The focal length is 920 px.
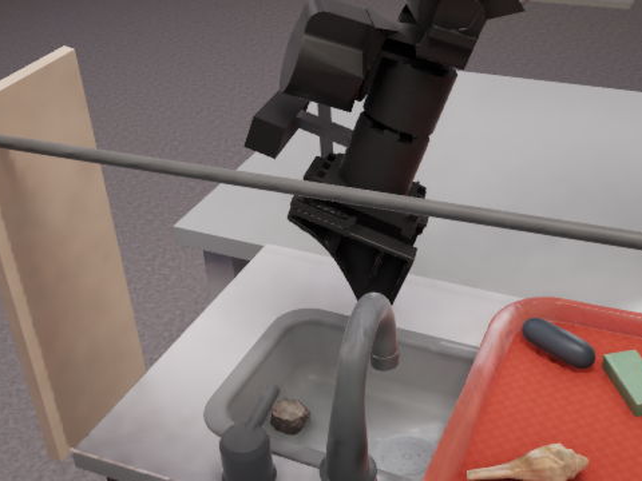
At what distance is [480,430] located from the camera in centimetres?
71.4

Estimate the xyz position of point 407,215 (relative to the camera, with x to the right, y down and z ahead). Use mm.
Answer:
(64, -18, 683)

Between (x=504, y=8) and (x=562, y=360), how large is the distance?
0.304 m

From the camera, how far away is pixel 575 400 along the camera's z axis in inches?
29.03

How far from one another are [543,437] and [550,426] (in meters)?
0.013

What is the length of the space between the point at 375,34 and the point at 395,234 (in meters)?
0.190

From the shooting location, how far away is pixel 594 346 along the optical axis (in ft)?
2.597

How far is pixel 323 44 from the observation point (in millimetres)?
634

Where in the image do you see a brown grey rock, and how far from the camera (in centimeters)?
(293, 420), 80.1 centimeters

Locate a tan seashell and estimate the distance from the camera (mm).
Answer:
(534, 466), 650 mm

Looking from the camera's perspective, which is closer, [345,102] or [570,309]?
[345,102]

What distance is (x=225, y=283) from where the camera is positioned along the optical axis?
106.4 cm

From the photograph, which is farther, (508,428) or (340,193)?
(508,428)

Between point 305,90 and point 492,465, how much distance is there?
30.9 cm

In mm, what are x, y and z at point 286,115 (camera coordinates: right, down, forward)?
(-26, -94, 689)

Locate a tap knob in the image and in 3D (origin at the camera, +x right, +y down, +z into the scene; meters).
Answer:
(253, 464), at (-0.049, 0.162, 0.664)

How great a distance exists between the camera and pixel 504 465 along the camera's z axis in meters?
0.664

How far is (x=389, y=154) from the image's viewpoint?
674 millimetres

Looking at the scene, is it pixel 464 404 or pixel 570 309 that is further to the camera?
pixel 570 309

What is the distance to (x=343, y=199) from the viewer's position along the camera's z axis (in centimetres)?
50.3

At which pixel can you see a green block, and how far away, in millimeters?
[638, 374], 738 millimeters
